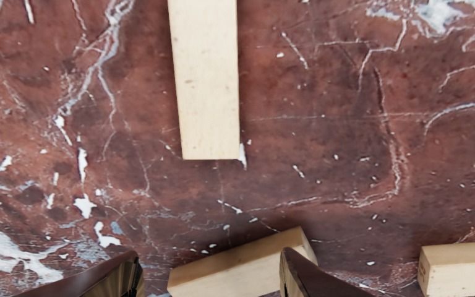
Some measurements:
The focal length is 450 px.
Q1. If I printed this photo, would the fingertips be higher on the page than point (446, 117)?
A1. no

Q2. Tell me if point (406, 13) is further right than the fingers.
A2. yes

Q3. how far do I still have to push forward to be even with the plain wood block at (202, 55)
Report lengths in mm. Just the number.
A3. 32

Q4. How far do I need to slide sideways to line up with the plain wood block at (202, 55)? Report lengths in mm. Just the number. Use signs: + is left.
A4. 3

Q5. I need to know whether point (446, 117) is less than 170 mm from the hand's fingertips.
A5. yes

